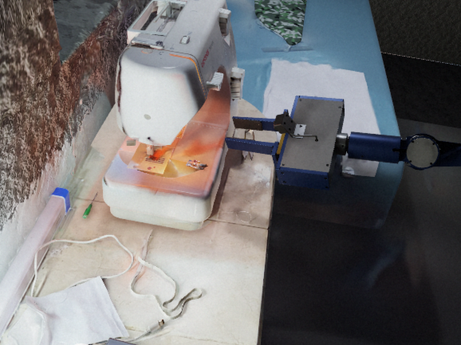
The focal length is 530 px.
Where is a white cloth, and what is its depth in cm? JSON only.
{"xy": [93, 304], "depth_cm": 73.7}
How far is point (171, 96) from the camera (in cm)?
74.1
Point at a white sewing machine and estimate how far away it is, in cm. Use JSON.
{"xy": [154, 76], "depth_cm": 72.2}
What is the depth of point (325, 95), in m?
1.568
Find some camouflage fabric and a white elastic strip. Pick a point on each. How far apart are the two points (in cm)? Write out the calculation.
Camouflage fabric: at (272, 1), depth ≈ 210.7 cm
White elastic strip: at (175, 308), depth ≈ 74.9 cm
Gap in the image plane ≈ 86.5 cm
Depth gap = 210.7 - 74.9 = 135.8 cm
Straight-line distance = sqrt(gap in the image plane^2 + depth gap^2) = sqrt(86.5^2 + 135.8^2) = 161.0 cm
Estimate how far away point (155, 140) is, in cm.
79.7
